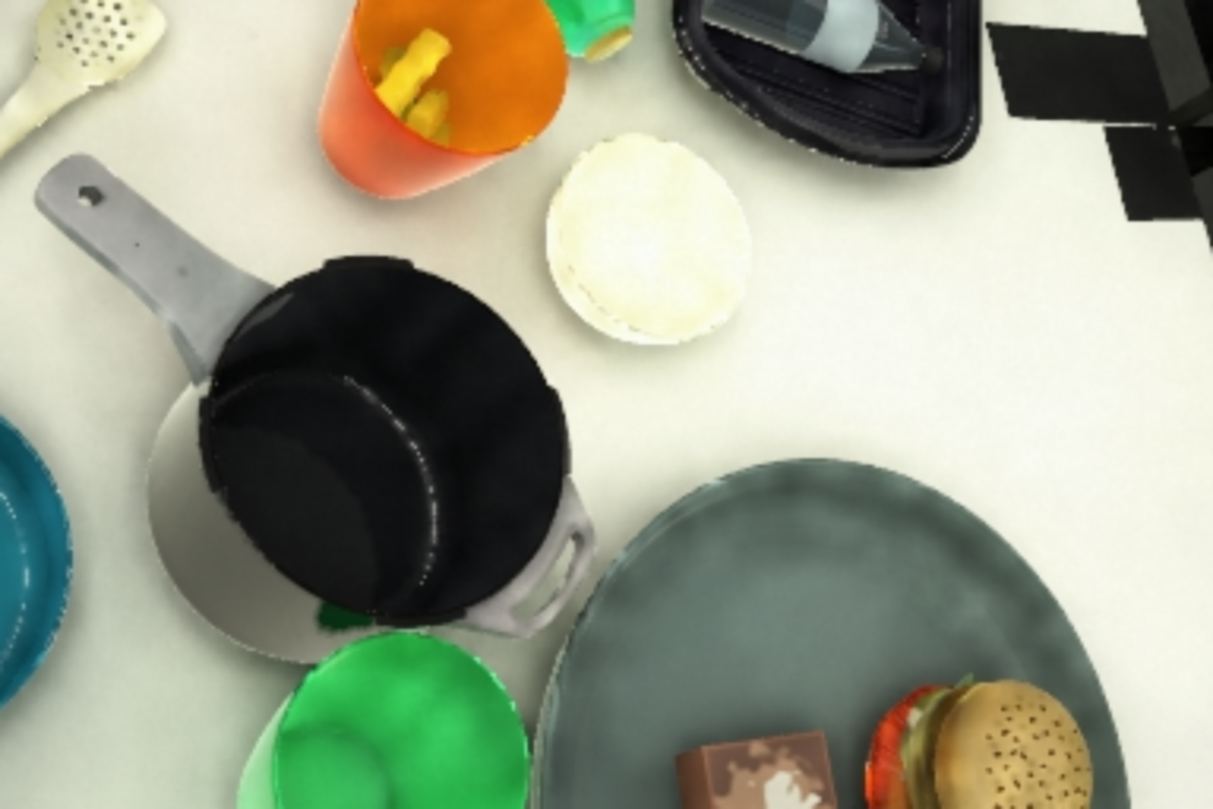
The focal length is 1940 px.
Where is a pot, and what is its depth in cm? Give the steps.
Location: (292, 456)
Endpoints: (155, 446), (508, 323)
Apparent size = sqrt((508 - 155)^2 + (446 - 323)^2) = 374 px
Actual size ≈ 11.6 cm
Distance = focal length * actual size / apparent size = 1940 * 11.6 / 374 = 60.2 cm
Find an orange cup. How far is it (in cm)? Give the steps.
Location: (494, 14)
Endpoints: (338, 44), (554, 116)
Apparent size = sqrt((554 - 338)^2 + (116 - 44)^2) = 228 px
Actual size ≈ 7.7 cm
Distance = focal length * actual size / apparent size = 1940 * 7.7 / 228 = 65.5 cm
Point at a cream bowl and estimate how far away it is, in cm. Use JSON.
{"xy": [668, 254], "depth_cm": 76.8}
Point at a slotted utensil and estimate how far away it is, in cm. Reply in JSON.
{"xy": [7, 127], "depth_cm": 64.1}
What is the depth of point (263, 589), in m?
0.57
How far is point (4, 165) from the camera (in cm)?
64.4
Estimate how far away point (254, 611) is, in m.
0.59
